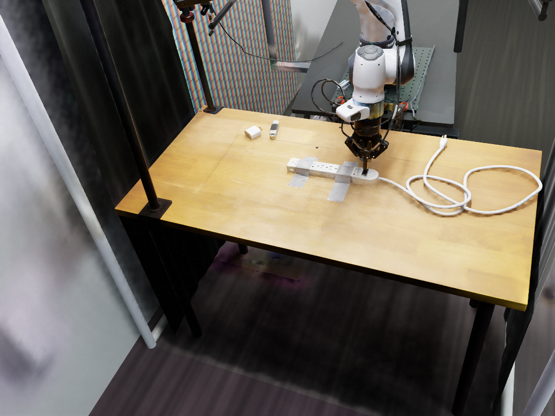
Tell me the distance from the viewpoint to the white power strip at (355, 179). No need to be exact. Reply in plain English.

In camera coordinates, the white power strip at (355, 179) has a depth of 1.6 m.

quick q: the spot at (533, 114) under 6 m from the cam? (yes/no)

yes

quick q: the spot at (184, 298) farther from cam than the spot at (27, 357)? (yes/no)

yes

Tell me if the spot at (93, 336) is nearer to the camera than 0.8 m. (yes/no)

no

How far are the white power strip at (355, 179) and the spot at (426, 58) from each other? No need to be exact. Reply in plain English.

distance from the white power strip at (355, 179) to the spot at (426, 58) is roughly 0.7 m

What depth would a depth sensor at the camera report for the spot at (426, 58)? No need to be exact. Reply in plain English.

From the viewpoint of this photo, the spot at (426, 58) is 2.0 m away.

